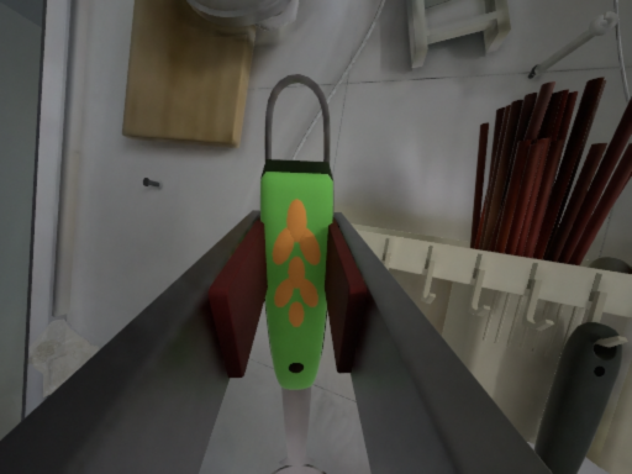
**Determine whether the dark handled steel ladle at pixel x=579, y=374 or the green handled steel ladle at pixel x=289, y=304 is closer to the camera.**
green handled steel ladle

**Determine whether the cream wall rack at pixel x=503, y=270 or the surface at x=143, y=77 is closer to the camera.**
cream wall rack at pixel x=503, y=270

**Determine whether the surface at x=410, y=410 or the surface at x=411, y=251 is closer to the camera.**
surface at x=410, y=410

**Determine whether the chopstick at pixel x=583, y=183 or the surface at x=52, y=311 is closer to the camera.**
chopstick at pixel x=583, y=183

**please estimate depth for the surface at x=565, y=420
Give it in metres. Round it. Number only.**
0.14

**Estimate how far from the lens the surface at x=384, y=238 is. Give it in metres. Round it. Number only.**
0.18

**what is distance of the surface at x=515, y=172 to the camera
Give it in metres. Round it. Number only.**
0.14

